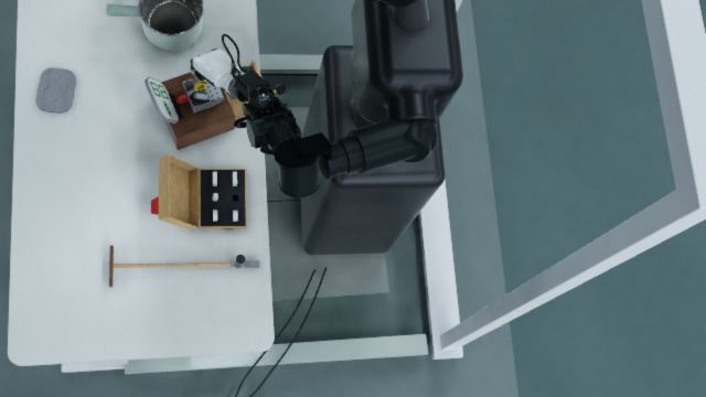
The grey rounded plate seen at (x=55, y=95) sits 7.2 feet from the camera.
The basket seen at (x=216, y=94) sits 7.0 feet from the camera.
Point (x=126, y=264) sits 6.8 feet from the camera.
